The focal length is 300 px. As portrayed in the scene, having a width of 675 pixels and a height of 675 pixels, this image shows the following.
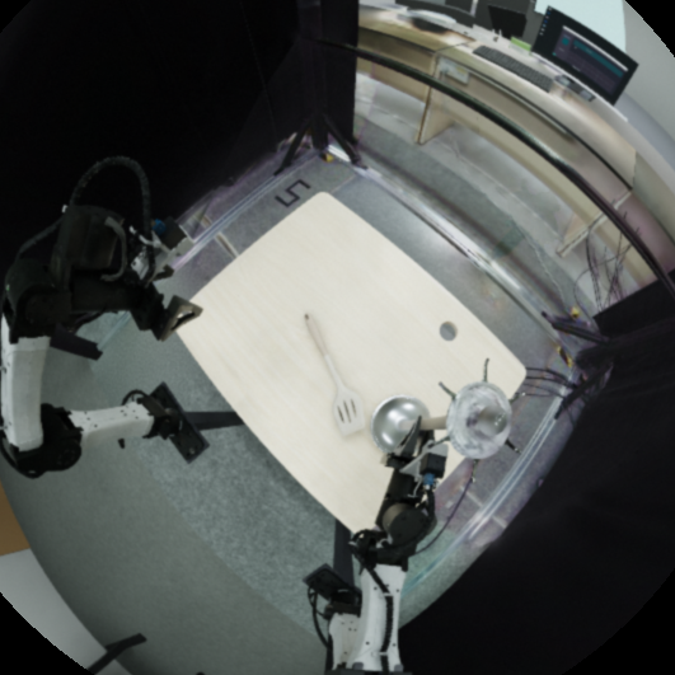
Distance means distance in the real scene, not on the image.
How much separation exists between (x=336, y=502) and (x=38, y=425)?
613 mm

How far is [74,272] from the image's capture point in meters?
0.23

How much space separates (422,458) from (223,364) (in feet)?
1.73

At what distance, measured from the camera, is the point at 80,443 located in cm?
32.5

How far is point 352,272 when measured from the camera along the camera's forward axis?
0.76 metres

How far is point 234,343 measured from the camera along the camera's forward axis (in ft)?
2.37

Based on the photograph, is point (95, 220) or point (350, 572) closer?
point (95, 220)

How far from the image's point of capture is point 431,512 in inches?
11.97

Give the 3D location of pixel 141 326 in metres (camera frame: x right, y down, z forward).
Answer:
(-0.261, -0.011, 0.337)

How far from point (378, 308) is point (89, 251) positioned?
630 mm

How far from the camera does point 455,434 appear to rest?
287 millimetres

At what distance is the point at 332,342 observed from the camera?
721 millimetres

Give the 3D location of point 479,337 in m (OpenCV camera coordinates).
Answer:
(0.373, 0.005, 0.719)

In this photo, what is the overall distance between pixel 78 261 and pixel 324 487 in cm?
64.8

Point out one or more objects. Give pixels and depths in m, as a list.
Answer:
- utensil stand (483,412): 0.270 m
- slotted spatula (342,398): 0.671 m

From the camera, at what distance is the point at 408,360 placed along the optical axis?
709 mm

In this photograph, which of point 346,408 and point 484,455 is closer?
point 484,455

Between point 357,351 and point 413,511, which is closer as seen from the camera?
point 413,511
